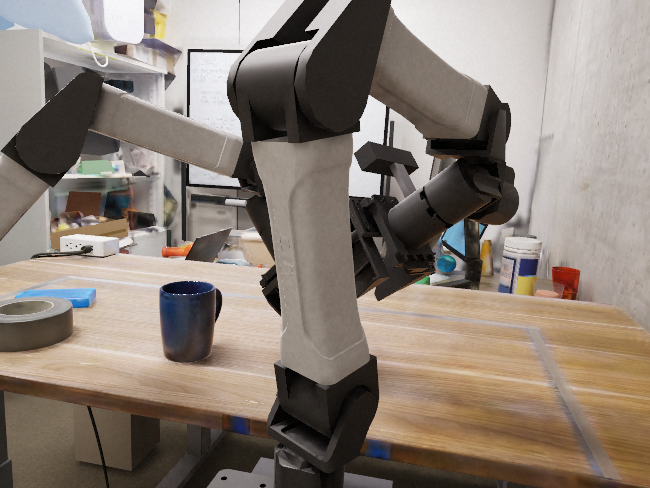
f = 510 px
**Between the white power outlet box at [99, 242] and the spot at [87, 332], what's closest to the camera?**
spot at [87, 332]

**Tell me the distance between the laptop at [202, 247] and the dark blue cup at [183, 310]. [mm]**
939

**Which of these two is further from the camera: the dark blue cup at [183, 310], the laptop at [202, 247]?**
laptop

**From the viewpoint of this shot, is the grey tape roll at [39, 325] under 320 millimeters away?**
no

